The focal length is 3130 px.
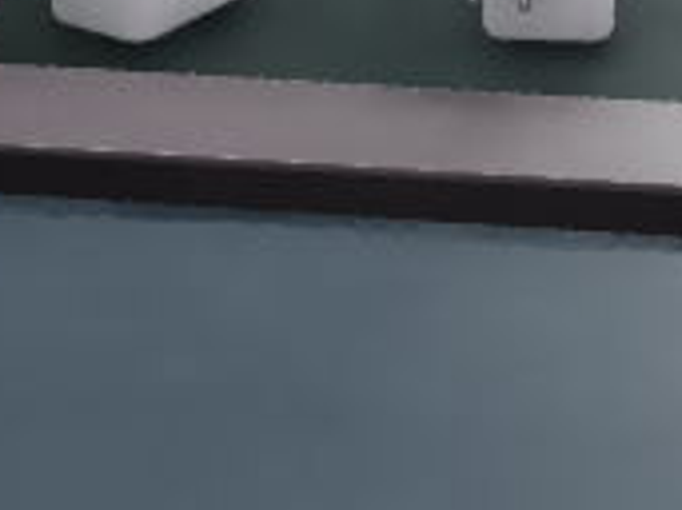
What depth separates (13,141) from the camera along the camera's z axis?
724 millimetres

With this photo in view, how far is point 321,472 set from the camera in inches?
24.05

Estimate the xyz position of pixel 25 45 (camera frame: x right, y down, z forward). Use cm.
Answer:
(-8.0, -5.3, 80.1)

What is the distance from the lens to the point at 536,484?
0.606m

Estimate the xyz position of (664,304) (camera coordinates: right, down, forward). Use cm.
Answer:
(6.9, 1.1, 67.4)

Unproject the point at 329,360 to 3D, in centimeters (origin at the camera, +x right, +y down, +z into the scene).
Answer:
(-0.2, 2.2, 65.2)

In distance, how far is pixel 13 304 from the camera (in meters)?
0.676

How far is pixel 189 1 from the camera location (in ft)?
2.653

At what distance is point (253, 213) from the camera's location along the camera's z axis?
71.6cm

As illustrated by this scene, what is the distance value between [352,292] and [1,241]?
8.3cm

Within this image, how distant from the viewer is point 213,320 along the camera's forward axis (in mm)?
668

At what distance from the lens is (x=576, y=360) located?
0.651m

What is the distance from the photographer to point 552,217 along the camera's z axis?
2.320 feet
